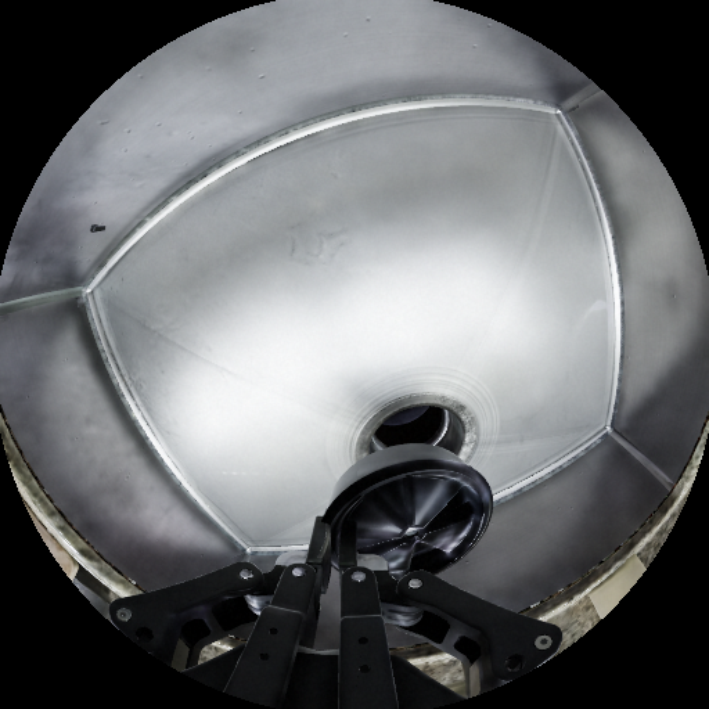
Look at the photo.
Input: distance from camera to the point at (513, 195)?
Output: 0.139 meters
Input: Of the two, the point at (461, 150) and the point at (263, 507), which is closest to the camera?
Output: the point at (461, 150)
Input: Which of the two, the point at (270, 266) or the point at (416, 377), is further from the camera?
Output: the point at (416, 377)
Input: What's the camera's distance to the point at (525, 529)?
Output: 0.166 meters
Input: depth from camera for the point at (148, 510)
Output: 0.151 meters
Input: How far would I have to move to get from the point at (416, 377) to the point at (461, 150) in a straight line?
Output: 0.180 meters
Input: Give an estimate of the distance between the point at (263, 507) and the point at (148, 510).
Output: 0.127 meters
